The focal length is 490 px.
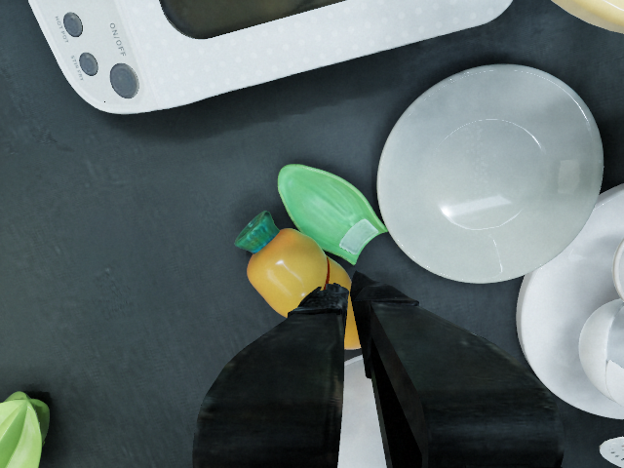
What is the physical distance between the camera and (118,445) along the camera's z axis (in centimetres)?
29.5

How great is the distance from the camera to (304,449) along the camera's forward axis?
2.68 inches

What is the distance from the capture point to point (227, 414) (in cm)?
7.0

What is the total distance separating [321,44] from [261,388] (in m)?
0.141

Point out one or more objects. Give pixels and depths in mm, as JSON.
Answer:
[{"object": "carrot", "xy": [291, 265], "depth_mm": 212}, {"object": "round plate", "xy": [495, 132], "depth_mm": 220}, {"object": "husk leaf", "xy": [332, 214], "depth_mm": 237}]

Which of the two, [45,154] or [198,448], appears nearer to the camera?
[198,448]

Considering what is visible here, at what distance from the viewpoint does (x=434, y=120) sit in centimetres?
21.5

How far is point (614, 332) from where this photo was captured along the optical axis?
0.763ft

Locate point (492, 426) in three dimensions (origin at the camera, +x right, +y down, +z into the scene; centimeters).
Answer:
(2.5, 2.7, 6.8)

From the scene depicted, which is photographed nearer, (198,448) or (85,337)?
(198,448)

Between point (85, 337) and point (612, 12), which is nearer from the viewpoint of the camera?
point (612, 12)

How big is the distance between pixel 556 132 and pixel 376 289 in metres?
0.141

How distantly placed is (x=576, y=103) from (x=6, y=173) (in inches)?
10.44

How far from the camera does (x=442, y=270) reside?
0.235m

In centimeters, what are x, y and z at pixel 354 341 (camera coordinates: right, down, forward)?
(2.0, 5.1, 23.0)

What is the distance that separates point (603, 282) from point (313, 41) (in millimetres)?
178

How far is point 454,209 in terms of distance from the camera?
233 millimetres

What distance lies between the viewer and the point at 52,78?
0.221 meters
